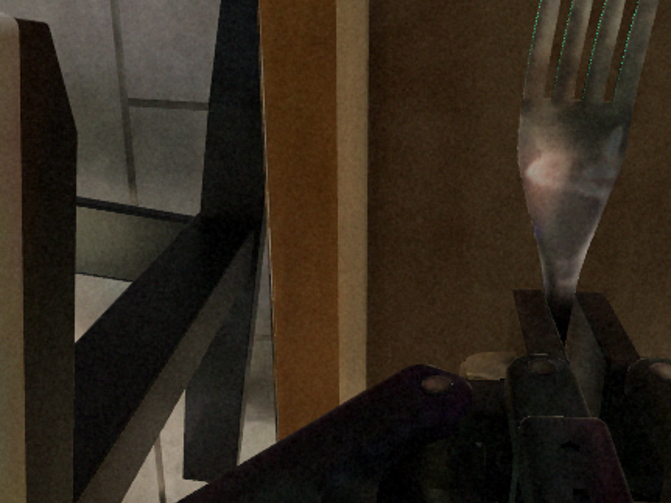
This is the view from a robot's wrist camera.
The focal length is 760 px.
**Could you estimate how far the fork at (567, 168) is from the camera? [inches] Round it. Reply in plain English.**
It's roughly 6 in from the lens.

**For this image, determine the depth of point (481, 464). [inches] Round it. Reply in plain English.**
5 in.

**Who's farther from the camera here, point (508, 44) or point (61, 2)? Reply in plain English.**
Point (61, 2) is further.

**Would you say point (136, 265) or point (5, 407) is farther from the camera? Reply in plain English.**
The farther one is point (136, 265).

